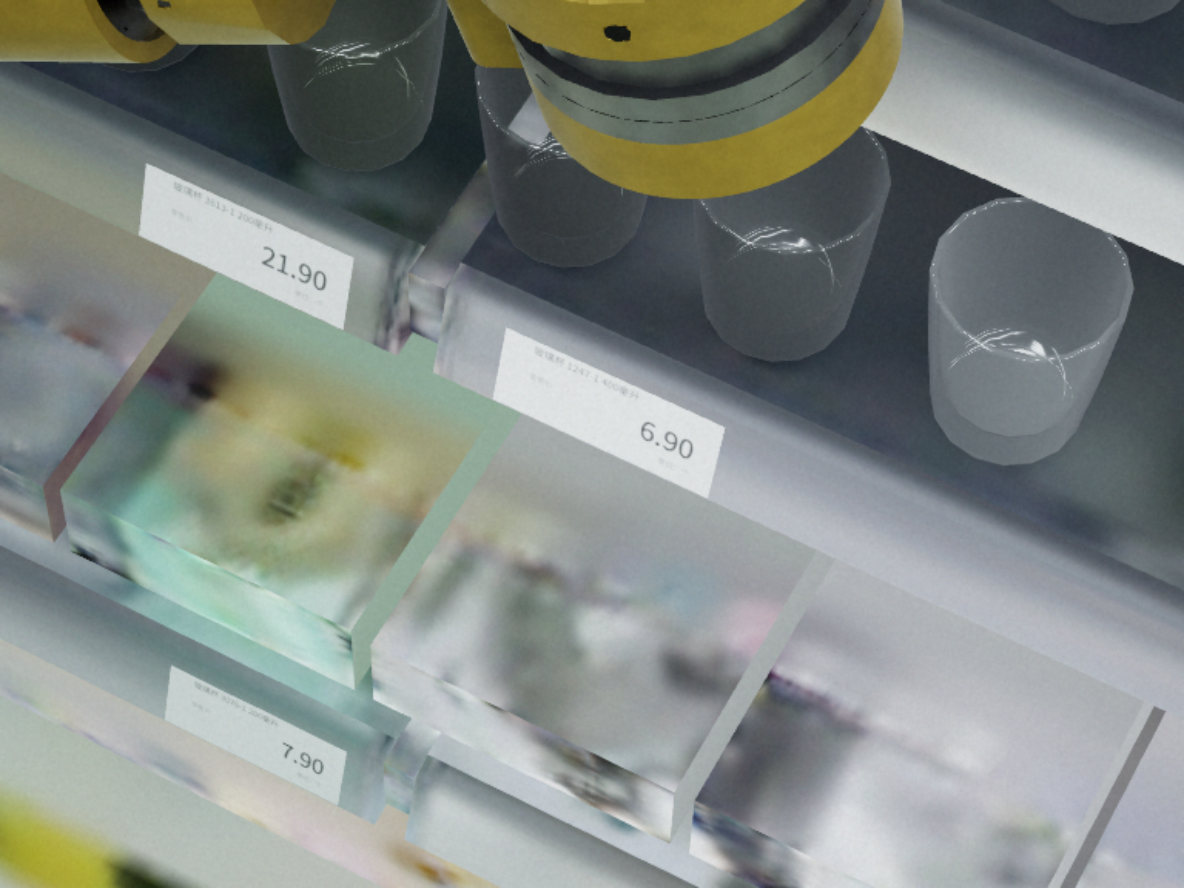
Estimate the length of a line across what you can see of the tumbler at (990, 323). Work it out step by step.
Physical size ≈ 7.0 cm
Opposite edges: (928, 297), (1103, 370)
Size in the image = sqrt((1103 - 928)^2 + (370 - 297)^2) = 190 px
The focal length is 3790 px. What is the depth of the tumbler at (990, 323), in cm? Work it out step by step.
Depth = focal length * physical size / size in the image = 3790 * 7.0 / 190 = 139.6 cm
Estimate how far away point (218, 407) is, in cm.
177.5
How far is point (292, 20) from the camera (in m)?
0.61
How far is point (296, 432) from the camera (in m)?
1.77
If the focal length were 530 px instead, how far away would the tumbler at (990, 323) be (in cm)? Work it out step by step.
Depth = focal length * physical size / size in the image = 530 * 7.0 / 190 = 19.5 cm
